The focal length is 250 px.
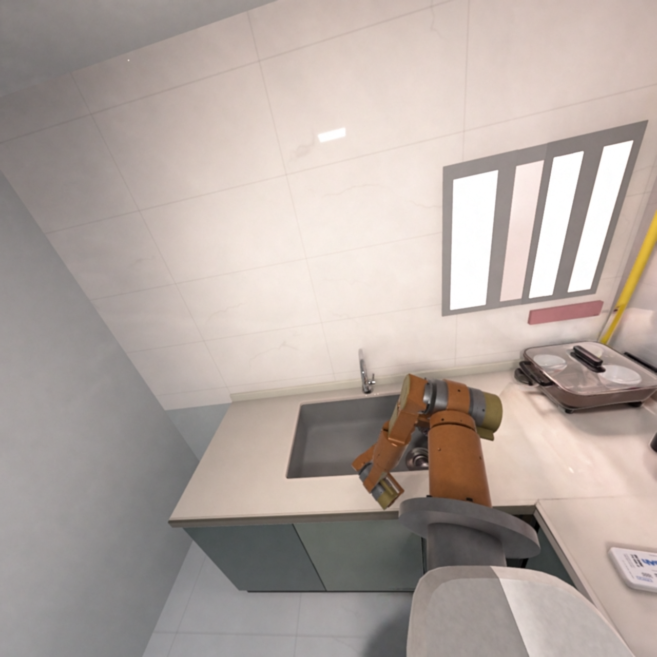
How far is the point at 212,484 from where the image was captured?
3.276 ft

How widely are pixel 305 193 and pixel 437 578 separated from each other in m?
1.019

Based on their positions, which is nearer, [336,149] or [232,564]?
[336,149]

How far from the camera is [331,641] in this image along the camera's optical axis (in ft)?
3.633

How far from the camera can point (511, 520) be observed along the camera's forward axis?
11.35 inches

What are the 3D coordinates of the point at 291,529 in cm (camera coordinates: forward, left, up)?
(92.3, 13.6, -73.5)

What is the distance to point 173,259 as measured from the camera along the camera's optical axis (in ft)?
3.511

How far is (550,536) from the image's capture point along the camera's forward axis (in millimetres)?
682

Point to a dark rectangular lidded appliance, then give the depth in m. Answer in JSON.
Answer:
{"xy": [534, 376], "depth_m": 0.995}

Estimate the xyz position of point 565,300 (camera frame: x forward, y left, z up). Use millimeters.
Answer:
(1061, -995, 117)

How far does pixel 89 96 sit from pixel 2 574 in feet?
5.124

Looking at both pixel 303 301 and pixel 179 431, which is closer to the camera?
pixel 303 301

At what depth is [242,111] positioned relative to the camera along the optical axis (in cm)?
82.3

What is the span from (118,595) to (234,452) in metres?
0.818

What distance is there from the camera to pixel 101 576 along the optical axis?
106.9 centimetres

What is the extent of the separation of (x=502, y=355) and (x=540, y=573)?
116.3cm

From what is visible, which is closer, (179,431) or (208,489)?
(208,489)

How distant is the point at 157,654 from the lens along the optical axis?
3.858ft
